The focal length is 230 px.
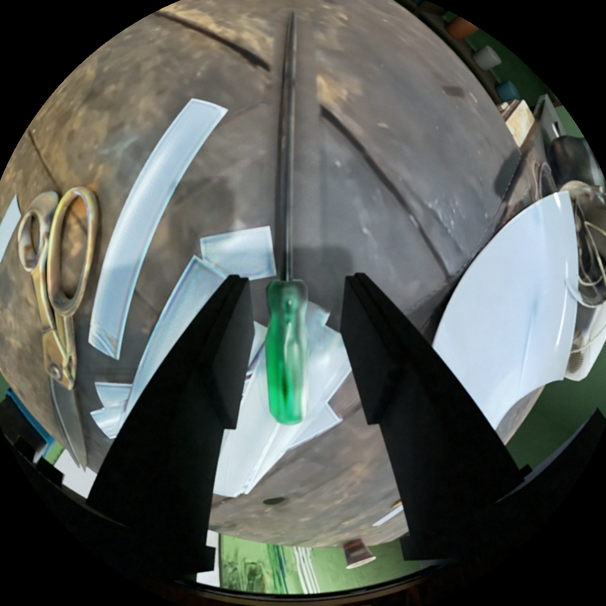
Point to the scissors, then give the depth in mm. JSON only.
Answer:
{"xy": [60, 344], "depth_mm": 73}

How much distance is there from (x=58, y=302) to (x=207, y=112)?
12.7 centimetres

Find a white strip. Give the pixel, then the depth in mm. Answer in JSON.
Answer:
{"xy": [155, 174], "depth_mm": 78}

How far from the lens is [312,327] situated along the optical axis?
0.11 m

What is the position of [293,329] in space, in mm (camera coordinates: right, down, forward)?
(-4, 11, 93)

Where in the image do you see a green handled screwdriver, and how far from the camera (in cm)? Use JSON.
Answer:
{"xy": [286, 408], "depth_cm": 9.7}

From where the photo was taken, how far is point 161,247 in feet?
0.29

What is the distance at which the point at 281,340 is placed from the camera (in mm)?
91

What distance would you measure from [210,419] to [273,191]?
0.309ft

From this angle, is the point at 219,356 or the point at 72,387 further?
the point at 72,387

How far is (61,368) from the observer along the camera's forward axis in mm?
74

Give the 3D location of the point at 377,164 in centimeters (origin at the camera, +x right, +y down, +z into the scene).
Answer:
(4.0, -7.6, 10.2)

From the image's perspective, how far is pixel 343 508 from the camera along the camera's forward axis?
17.1 cm

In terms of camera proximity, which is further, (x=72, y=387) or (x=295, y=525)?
(x=295, y=525)

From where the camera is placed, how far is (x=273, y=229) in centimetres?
9.9

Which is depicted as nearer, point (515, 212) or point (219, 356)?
point (219, 356)

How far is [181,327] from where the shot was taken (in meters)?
0.09

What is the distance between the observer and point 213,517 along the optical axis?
138mm

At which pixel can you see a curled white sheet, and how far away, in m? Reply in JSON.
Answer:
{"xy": [528, 295], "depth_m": 0.151}

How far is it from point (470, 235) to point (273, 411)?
172 millimetres

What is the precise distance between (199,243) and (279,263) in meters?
0.04
